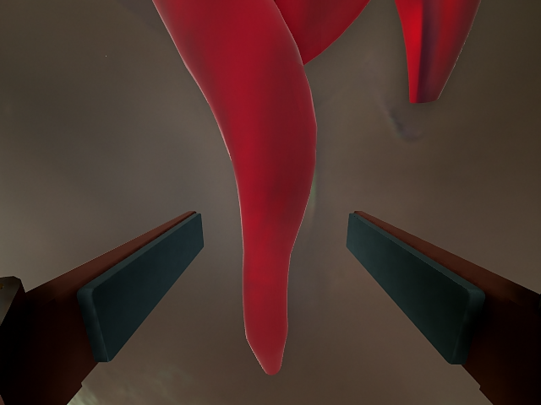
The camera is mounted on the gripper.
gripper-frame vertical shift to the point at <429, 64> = 99 mm up
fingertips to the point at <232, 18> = 25 mm left, 117 mm up, 19 mm forward
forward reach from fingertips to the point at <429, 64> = 32 mm
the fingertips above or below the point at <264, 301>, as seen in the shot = above
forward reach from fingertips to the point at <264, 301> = 28 mm
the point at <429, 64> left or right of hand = right
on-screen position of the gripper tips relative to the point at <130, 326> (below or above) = above
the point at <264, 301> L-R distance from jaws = 8 mm left
